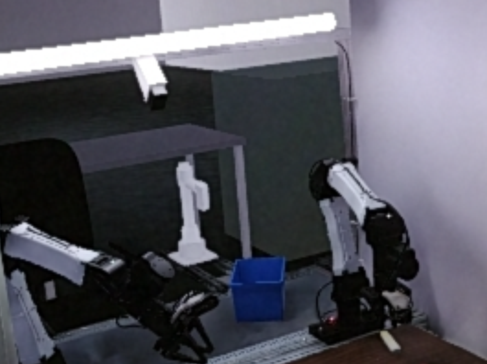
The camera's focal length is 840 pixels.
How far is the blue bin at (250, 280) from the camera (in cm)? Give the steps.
Actual size ≈ 14.3 cm
Opposite edges: (231, 290), (284, 290)
Apparent size = 284 − 231 = 53 px
Depth = focal length × actual size / apparent size = 840 × 14.3 / 53 = 226.6 cm
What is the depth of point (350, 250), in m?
2.10
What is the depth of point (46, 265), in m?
1.65
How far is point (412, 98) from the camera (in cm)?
213.0
